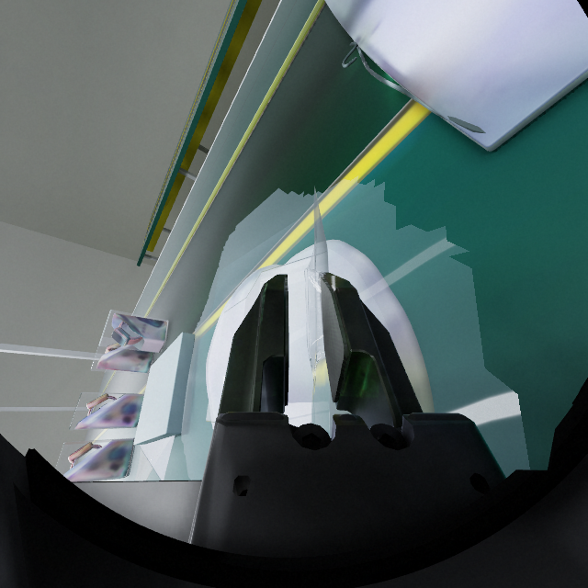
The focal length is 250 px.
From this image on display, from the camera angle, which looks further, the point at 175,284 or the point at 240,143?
the point at 175,284

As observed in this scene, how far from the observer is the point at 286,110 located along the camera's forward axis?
37.1 cm

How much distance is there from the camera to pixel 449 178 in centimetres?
13.4

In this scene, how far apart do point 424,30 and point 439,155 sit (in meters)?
0.105

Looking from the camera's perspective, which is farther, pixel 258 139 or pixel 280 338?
pixel 258 139

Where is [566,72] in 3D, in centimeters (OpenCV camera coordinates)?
(11.0, -9.0, 10.1)

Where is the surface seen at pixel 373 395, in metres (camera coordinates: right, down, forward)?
(0.019, 0.024, 0.058)

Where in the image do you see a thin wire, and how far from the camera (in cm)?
[388,84], 19.2 cm

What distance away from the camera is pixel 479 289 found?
110 mm

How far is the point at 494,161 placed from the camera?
11.9 cm

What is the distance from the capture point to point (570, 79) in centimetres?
9.9

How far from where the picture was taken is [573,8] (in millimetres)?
105

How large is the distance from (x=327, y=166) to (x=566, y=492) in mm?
266

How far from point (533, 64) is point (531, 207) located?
2.66 inches

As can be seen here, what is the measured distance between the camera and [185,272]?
0.651 m

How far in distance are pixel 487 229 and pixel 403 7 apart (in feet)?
0.697

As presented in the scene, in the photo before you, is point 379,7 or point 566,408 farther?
point 379,7

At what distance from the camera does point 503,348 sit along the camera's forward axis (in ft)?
0.322
